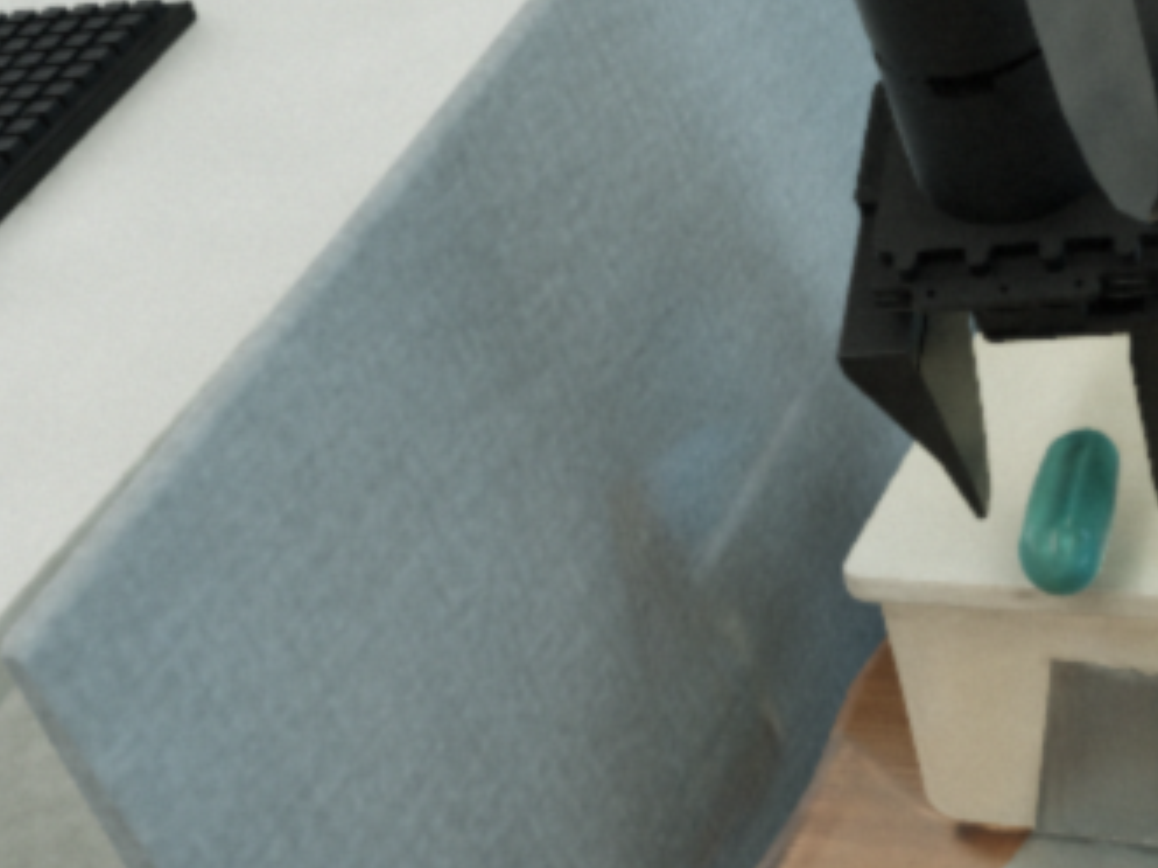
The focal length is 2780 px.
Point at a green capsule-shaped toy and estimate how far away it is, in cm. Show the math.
Pixel: (1068, 537)
Edge pixels: (1028, 501), (1115, 522)
Size in pixels = √((1115 − 1028)² + (522 − 501)²) = 89 px
Actual size ≈ 2.5 cm
Depth = focal length × actual size / size in pixels = 2780 × 2.5 / 89 = 78.1 cm
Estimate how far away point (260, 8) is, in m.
1.452
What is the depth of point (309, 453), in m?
0.780
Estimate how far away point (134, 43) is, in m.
1.413
